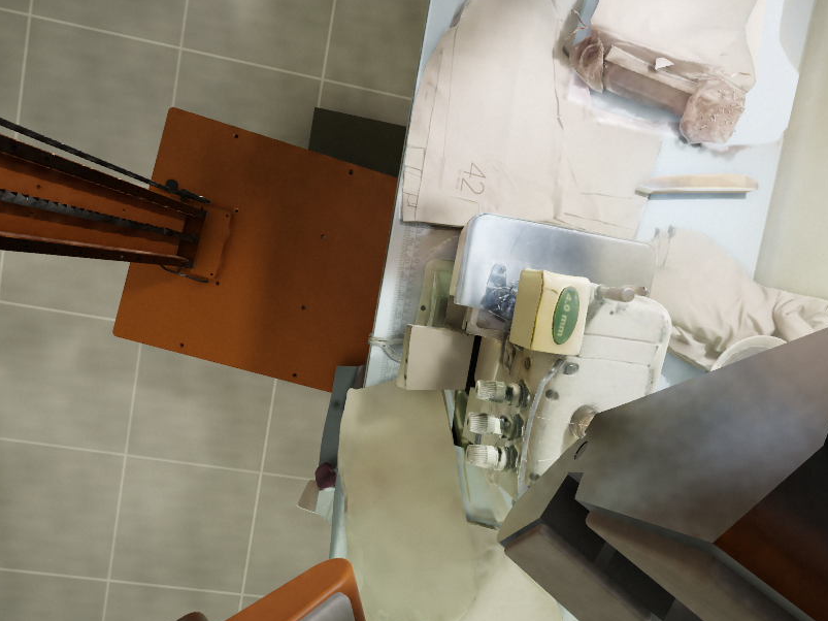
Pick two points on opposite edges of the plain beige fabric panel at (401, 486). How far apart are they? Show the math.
Real size ≈ 33.1 cm
Edges: (384, 382), (423, 614)
Size in pixels = √((423 - 384)² + (614 - 382)²) = 235 px
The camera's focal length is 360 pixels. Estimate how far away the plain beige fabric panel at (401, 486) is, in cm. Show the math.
Distance = focal length × real size / size in pixels = 360 × 33.1 / 235 = 50.7 cm
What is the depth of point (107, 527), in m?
1.233
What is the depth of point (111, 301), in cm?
118.7
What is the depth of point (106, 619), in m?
1.253
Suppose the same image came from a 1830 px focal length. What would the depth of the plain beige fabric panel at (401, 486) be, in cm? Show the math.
Distance = focal length × real size / size in pixels = 1830 × 33.1 / 235 = 257.8 cm
